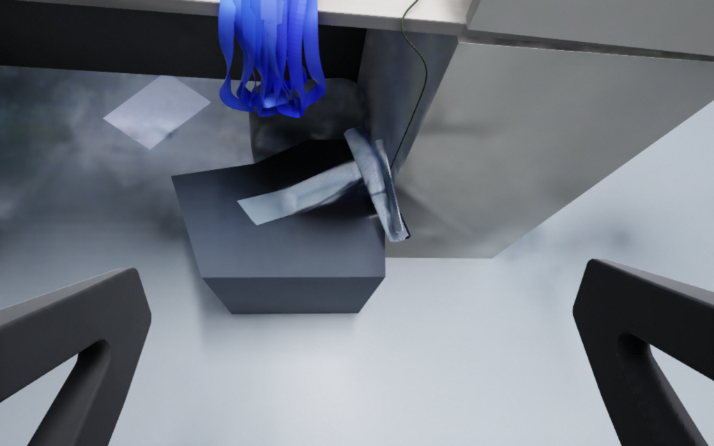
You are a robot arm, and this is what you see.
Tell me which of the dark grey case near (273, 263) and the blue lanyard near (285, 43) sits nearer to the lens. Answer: Closer: the blue lanyard
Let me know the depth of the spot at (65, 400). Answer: Its depth is about 71 mm.
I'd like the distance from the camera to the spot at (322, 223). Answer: Roughly 739 mm from the viewpoint.
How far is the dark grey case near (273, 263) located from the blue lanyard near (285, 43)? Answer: I'd say 391 mm.
